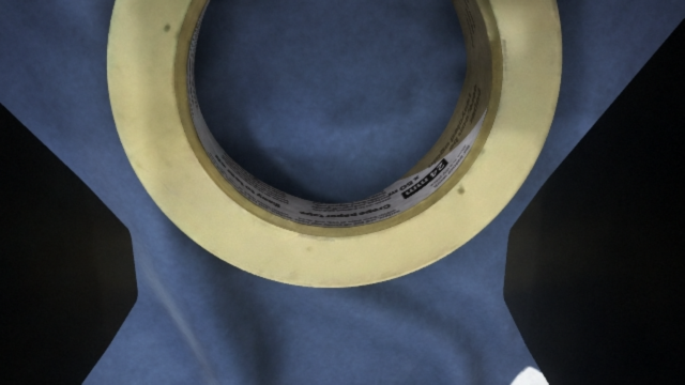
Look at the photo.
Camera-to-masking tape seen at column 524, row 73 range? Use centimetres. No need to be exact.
16 centimeters
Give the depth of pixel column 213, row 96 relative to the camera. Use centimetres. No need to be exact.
18 centimeters
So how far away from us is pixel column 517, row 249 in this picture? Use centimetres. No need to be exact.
9 centimeters
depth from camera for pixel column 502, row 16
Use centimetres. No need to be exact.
16 centimeters
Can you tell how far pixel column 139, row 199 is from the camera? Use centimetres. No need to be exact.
17 centimeters
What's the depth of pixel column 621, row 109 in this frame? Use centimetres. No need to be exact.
6 centimeters
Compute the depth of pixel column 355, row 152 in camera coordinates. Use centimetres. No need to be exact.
19 centimeters
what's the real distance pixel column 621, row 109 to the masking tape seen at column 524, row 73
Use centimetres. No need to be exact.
11 centimeters
